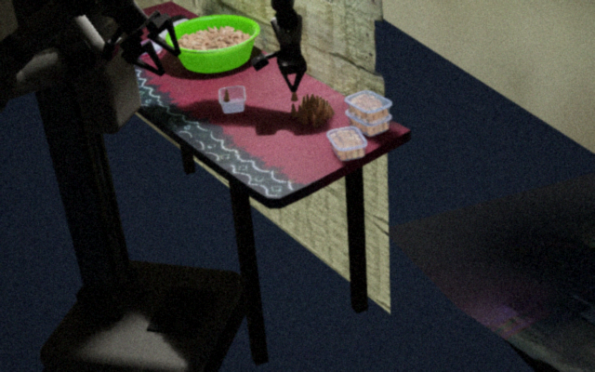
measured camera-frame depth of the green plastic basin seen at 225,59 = 2.68m
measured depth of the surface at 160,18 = 1.79m
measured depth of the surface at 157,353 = 2.37m
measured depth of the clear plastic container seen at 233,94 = 2.55m
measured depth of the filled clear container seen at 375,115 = 2.26m
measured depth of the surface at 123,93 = 2.15m
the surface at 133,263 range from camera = 2.74m
